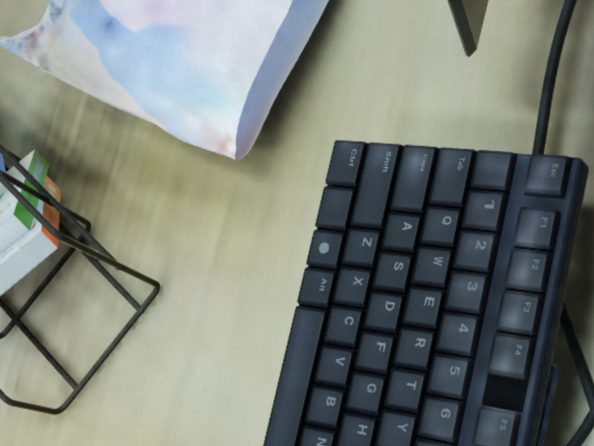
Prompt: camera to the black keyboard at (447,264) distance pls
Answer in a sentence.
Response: The camera's distance to the black keyboard at (447,264) comes out to 572mm.

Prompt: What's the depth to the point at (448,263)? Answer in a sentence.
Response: The depth of the point at (448,263) is 572mm.

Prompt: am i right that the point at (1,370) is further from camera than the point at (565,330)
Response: yep

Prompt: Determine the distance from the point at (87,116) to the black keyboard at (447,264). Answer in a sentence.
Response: The point at (87,116) and the black keyboard at (447,264) sit about 302mm from each other.

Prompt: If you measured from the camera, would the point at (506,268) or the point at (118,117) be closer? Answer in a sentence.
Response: Comparing the point at (506,268) with the point at (118,117), the nearer to the camera is the point at (506,268).

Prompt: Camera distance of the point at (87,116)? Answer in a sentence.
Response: The camera's distance to the point at (87,116) comes out to 784mm.

